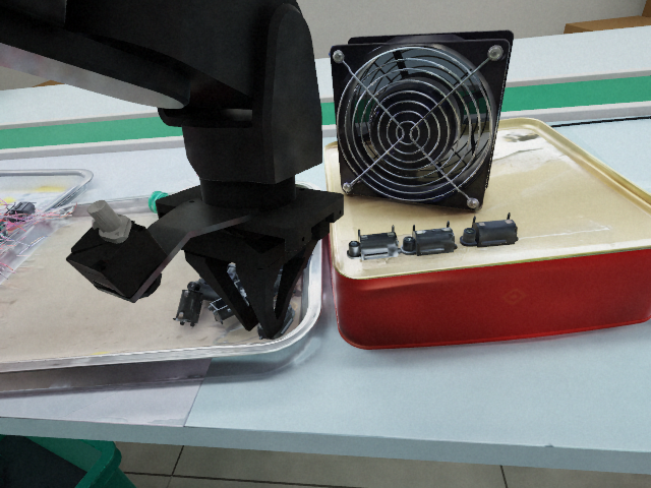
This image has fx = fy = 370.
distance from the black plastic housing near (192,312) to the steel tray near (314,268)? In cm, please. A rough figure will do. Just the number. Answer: 11
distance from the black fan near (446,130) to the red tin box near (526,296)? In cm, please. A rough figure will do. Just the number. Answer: 13
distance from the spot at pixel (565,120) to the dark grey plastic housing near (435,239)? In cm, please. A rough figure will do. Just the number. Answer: 47
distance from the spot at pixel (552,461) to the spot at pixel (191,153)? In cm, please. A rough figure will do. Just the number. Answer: 27
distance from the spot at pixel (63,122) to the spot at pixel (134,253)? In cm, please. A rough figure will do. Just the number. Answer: 93
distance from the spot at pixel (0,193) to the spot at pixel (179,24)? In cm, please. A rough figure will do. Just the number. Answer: 59
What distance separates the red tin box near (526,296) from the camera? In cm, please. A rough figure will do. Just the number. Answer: 25
